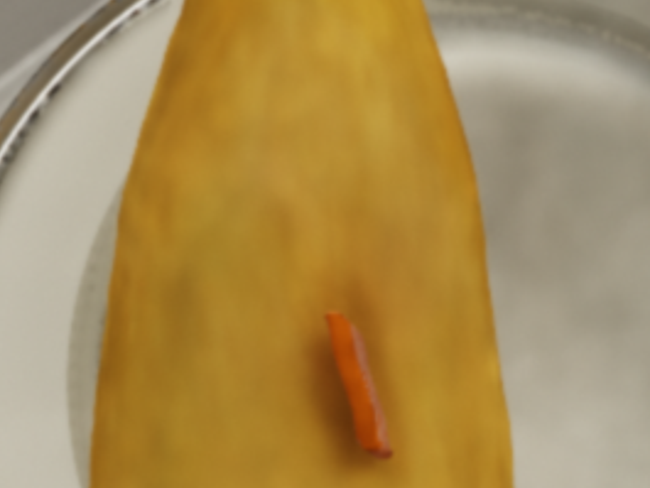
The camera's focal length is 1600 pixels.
<question>Please verify whether the lens is less than 35 centimeters from the point at 518,302. Return JSON.</question>
<answer>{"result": true}</answer>
<question>Please verify whether the lens is less than 7 centimeters from the yellow toy carrot at 315,467. Return JSON.</question>
<answer>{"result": false}</answer>
<question>Please verify whether the lens is less than 15 centimeters from the point at 638,459. Return JSON.</question>
<answer>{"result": false}</answer>
<question>Please verify whether the lens is less than 12 centimeters from the point at 494,25. Return JSON.</question>
<answer>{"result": false}</answer>
<question>Please verify whether the lens is less than 12 centimeters from the point at 570,305. Return JSON.</question>
<answer>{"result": false}</answer>
<question>Please verify whether the lens is less than 42 centimeters from the point at 491,136. Return JSON.</question>
<answer>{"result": true}</answer>
